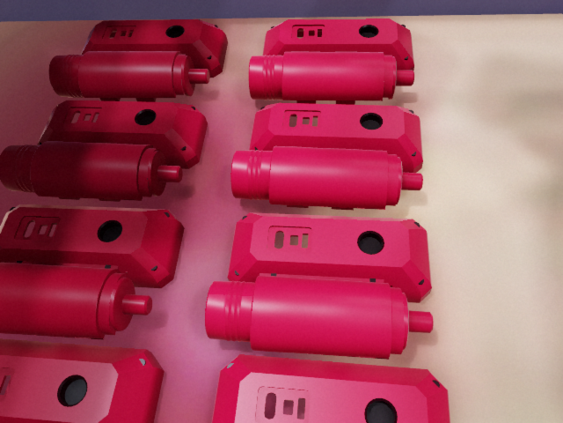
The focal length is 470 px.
pixel 13,60 depth (m) = 0.320
distance to pixel 179,57 minus distance to pixel 179,416 (m) = 0.078
distance camera to pixel 371,14 (m) = 0.317
pixel 313,24 depth (m) = 0.287
camera range to pixel 112,420 (m) = 0.179
